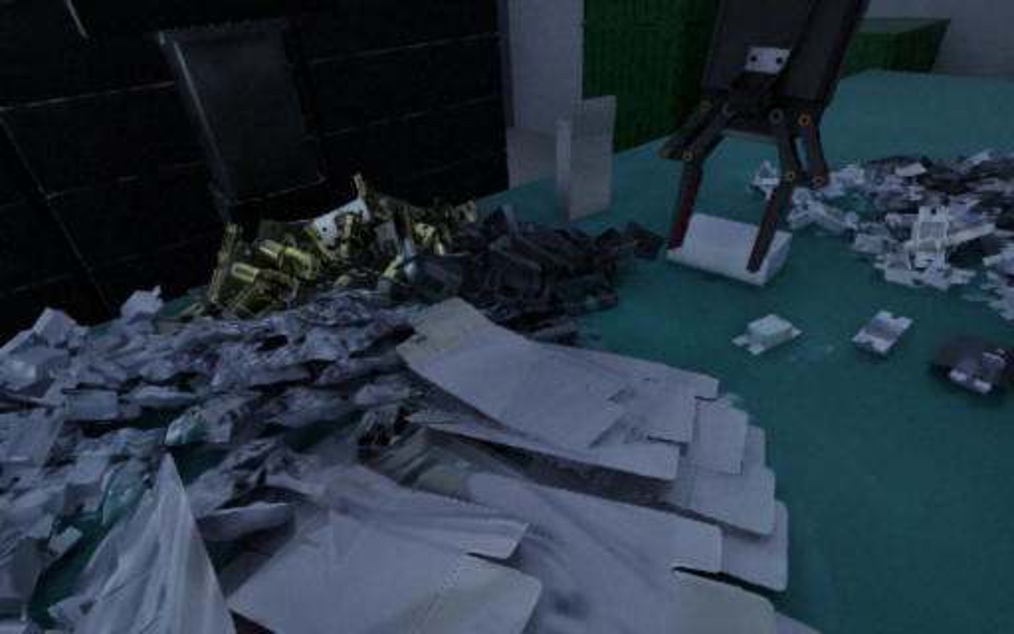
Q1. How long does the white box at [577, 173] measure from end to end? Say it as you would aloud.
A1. One hundred fifty-four millimetres

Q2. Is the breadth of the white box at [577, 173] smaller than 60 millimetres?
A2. No

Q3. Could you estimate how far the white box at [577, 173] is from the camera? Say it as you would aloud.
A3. Six hundred ninety-seven millimetres

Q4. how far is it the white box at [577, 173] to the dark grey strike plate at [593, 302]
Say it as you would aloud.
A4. Two hundred thirty-seven millimetres

